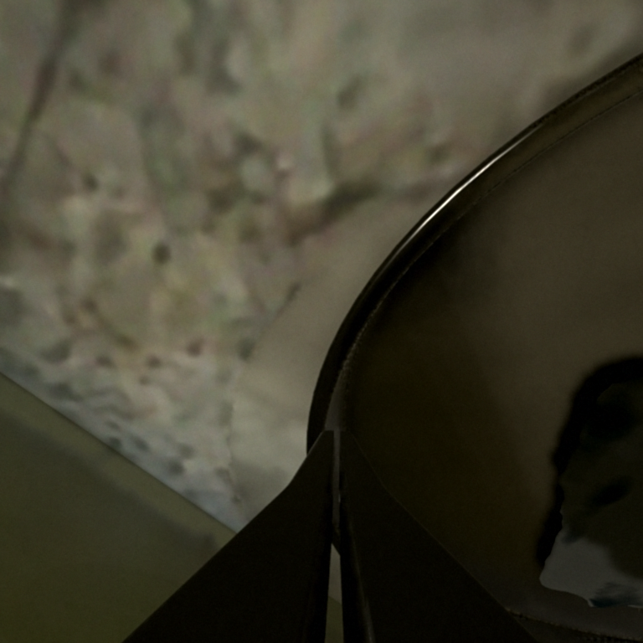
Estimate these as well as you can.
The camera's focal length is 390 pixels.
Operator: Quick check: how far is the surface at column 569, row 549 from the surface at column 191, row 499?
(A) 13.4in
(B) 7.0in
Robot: B
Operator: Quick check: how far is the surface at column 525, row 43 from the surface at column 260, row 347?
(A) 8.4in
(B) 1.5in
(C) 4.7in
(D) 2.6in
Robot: C
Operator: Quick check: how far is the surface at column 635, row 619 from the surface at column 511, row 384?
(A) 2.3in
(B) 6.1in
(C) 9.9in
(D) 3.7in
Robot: B
